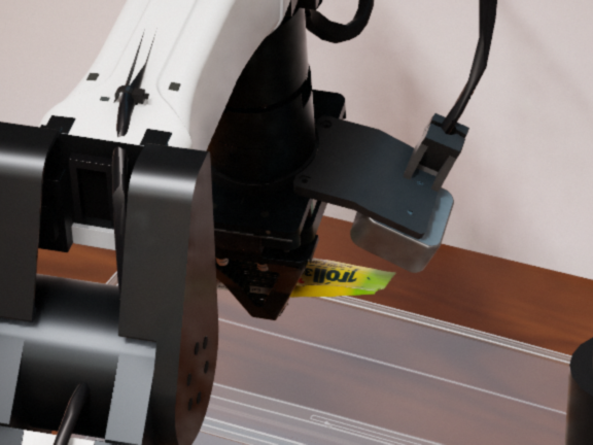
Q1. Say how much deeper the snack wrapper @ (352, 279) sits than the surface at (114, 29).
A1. About 26.4 centimetres

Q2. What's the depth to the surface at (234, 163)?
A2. About 130.8 centimetres

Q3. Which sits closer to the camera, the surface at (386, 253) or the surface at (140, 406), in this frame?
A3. The surface at (140, 406)

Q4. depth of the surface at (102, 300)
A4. About 106.5 centimetres

